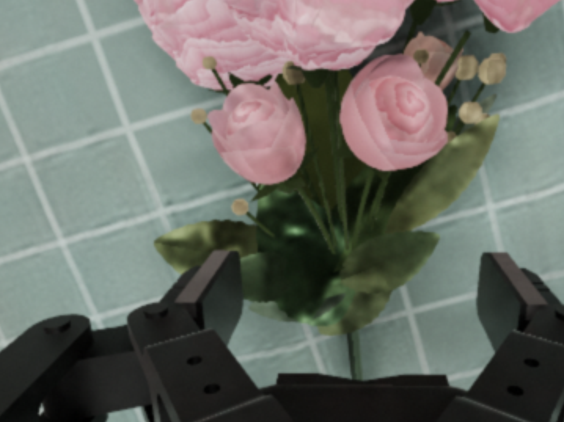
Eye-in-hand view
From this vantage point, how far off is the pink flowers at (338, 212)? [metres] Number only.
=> 0.18
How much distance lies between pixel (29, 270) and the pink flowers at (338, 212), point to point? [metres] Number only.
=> 0.16
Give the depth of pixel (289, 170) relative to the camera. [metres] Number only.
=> 0.14
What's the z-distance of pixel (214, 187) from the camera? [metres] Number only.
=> 0.23
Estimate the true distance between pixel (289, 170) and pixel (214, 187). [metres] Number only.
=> 0.09
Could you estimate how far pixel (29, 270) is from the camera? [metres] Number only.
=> 0.25
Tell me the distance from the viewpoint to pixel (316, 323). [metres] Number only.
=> 0.19
